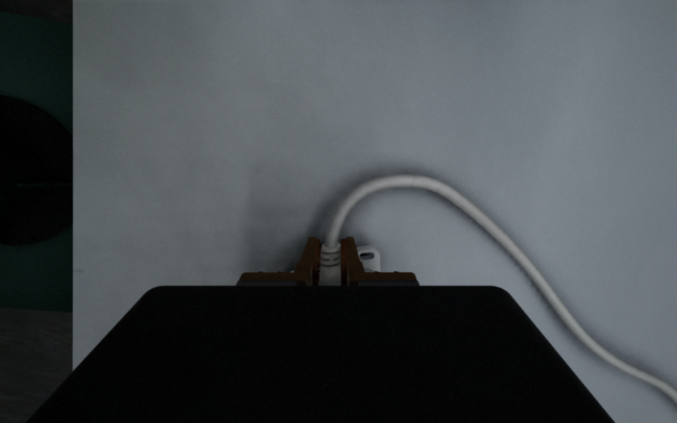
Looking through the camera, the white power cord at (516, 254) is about 23.4cm away.
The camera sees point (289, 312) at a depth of 11.7cm.
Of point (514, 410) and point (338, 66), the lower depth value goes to point (514, 410).
